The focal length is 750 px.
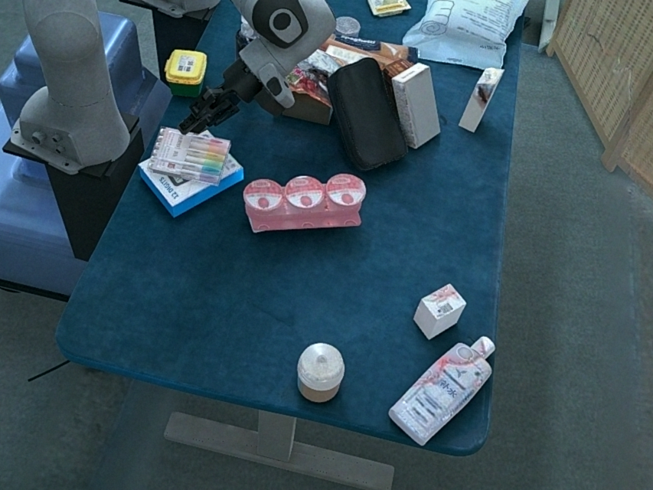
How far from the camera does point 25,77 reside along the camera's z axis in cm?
158.1

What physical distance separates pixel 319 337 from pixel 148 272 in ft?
1.046

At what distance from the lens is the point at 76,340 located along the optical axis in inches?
47.62

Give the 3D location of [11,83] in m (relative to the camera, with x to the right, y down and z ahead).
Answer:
(-0.675, -0.346, 1.600)

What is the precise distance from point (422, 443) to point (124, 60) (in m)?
1.034

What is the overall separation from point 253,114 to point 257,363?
1.858 feet

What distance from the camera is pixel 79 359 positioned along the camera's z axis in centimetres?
119.7

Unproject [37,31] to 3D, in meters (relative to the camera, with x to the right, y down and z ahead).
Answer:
(-0.427, -0.317, 1.104)

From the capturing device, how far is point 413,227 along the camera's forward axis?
1.405 meters

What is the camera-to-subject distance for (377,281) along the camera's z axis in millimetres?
1328

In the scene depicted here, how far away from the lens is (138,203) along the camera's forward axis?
1.382m

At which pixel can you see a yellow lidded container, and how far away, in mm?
(191, 71), 1517 mm

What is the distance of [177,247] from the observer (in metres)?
1.332

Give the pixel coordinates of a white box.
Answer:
[415, 82]

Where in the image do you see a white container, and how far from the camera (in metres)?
(467, 366), 1.206 metres

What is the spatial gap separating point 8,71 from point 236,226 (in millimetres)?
673

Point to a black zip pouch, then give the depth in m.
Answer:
(370, 143), 1.443 m

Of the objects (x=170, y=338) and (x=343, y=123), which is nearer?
(x=170, y=338)

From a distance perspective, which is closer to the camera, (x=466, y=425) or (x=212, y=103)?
(x=466, y=425)

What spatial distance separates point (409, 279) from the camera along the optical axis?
1.337 meters
